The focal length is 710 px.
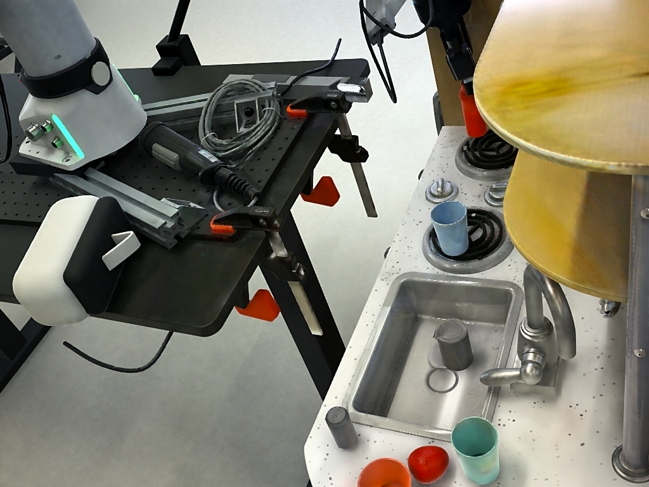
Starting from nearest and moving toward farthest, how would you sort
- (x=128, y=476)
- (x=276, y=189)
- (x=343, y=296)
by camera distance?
(x=276, y=189) < (x=128, y=476) < (x=343, y=296)

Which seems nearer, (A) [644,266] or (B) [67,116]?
(A) [644,266]

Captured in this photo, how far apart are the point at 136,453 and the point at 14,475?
1.018ft

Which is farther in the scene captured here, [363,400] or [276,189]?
[276,189]

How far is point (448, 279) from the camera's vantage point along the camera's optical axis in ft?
3.27

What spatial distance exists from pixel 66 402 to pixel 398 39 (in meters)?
1.76

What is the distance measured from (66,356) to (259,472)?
723mm

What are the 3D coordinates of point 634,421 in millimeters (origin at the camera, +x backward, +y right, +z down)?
(-677, 294, 169)

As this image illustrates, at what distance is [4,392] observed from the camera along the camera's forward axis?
1.89 meters

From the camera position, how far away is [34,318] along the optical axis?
2.962 ft

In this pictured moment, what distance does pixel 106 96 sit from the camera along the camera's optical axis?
1059 mm

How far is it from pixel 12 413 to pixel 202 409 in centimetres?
53.7

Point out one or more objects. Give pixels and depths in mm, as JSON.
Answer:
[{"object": "tap spout", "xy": [559, 307], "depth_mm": 691}, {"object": "teal cup", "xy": [479, 469], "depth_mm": 746}, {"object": "black cylinder", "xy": [187, 151], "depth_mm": 1043}, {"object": "grey cable", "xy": [259, 127], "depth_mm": 1089}, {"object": "grey cylinder", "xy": [461, 358], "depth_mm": 951}, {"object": "headset", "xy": [70, 276], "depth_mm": 864}]

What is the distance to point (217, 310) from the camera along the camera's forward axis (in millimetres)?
877

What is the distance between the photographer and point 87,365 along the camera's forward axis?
1.88 metres

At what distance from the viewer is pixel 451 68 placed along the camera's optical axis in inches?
37.91

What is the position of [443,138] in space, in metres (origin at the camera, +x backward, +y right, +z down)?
(-1.244, 0.208, -0.183)

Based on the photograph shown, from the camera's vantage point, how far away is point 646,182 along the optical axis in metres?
0.49
